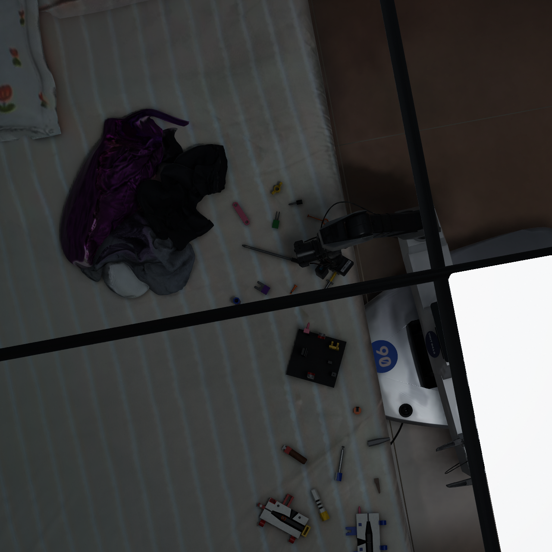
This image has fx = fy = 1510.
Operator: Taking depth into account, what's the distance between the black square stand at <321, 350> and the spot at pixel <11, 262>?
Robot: ~3.1ft
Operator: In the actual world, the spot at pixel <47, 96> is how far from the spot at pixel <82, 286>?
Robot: ~1.9ft
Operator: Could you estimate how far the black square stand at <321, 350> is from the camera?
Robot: ~14.4ft
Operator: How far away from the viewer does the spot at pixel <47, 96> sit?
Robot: ~14.7ft
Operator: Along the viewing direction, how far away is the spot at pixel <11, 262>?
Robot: ~14.7ft
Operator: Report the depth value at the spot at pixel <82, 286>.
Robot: ~14.6ft
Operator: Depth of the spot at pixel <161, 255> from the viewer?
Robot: ~14.3ft
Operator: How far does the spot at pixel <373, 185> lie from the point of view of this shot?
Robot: ~16.0ft
